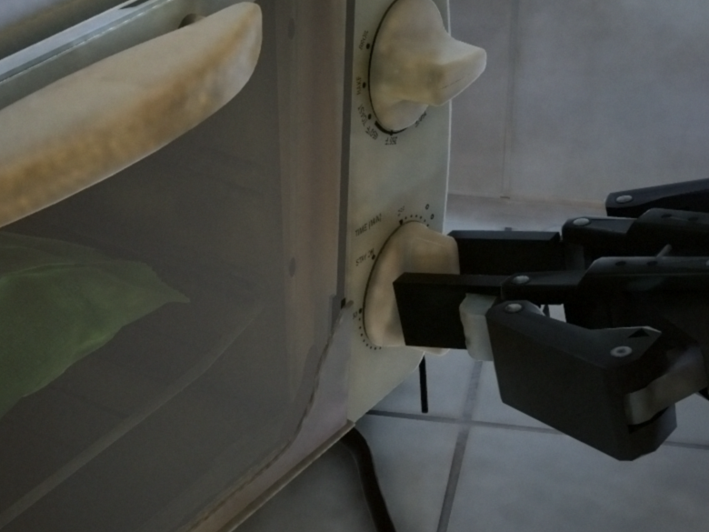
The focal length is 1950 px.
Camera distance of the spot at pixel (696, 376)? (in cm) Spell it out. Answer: Fifty centimetres.
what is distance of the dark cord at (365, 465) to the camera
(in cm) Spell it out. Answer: Sixty-two centimetres.
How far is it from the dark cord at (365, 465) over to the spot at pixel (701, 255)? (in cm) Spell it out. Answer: Fourteen centimetres.
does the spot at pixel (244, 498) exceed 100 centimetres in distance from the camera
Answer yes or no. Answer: No.
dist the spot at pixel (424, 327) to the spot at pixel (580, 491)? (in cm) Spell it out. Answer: Nine centimetres.
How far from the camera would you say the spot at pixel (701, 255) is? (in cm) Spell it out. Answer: Fifty-five centimetres.
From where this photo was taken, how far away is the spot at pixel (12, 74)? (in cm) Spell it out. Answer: Forty-one centimetres.
